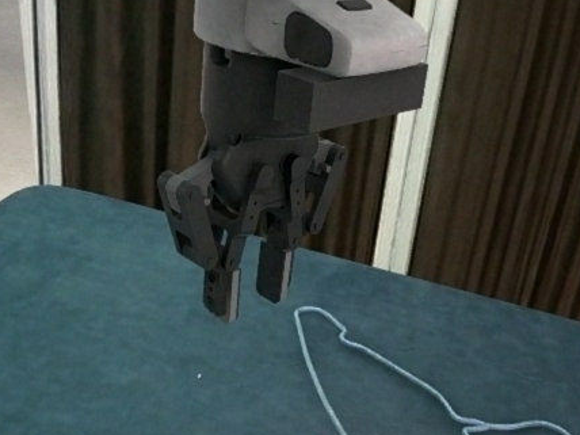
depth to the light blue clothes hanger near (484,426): 0.76 meters
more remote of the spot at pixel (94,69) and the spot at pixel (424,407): the spot at pixel (94,69)
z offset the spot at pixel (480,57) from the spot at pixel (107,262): 0.16 meters
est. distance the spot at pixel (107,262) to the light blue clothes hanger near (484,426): 0.44 meters
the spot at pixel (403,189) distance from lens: 1.25 meters
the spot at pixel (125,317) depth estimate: 0.88 meters
